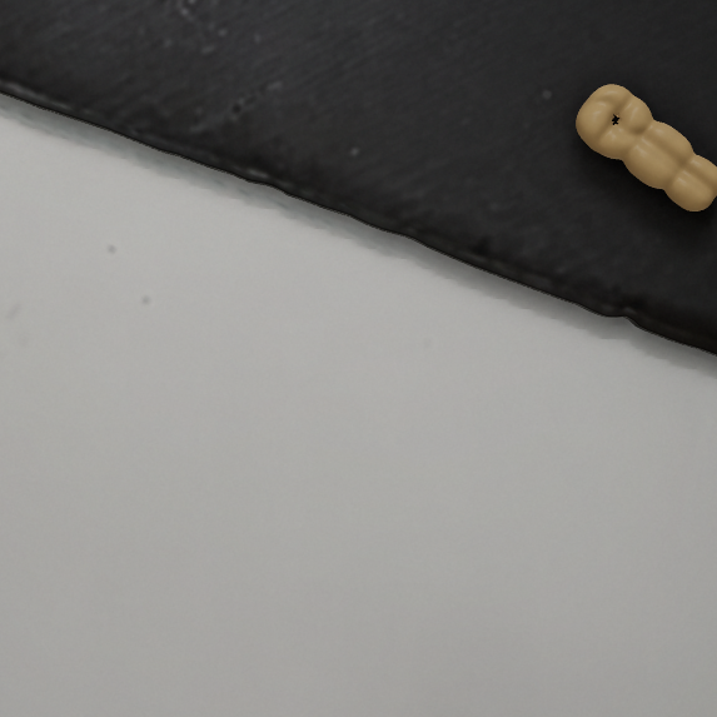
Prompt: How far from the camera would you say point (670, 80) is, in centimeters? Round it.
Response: 21 cm from the camera.

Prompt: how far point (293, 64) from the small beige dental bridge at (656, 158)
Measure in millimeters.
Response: approx 59 mm

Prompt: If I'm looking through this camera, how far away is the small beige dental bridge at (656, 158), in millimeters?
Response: 204 mm, roughly.

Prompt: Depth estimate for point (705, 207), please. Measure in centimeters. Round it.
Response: The camera is 21 cm from point (705, 207).

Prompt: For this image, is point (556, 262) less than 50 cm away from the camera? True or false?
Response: True

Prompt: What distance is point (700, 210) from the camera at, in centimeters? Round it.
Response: 21 cm or so.

